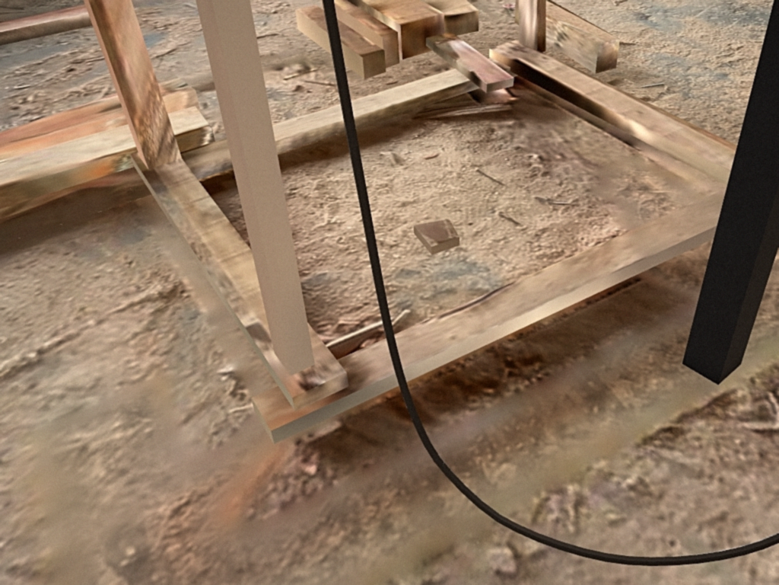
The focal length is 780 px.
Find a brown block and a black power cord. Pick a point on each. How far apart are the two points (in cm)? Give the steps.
Brown block: at (430, 235), depth ≈ 100.7 cm
Black power cord: at (616, 558), depth ≈ 65.5 cm
Gap across the image ≈ 32.6 cm
Depth gap = 100.7 − 65.5 = 35.2 cm
Distance = √(gap across the image² + depth gap²) = √(32.6² + 35.2²) = 48.0 cm
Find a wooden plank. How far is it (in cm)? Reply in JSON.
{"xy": [564, 35], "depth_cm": 140.5}
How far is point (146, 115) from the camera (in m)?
1.078
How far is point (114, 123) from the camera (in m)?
1.254
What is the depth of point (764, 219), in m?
0.670
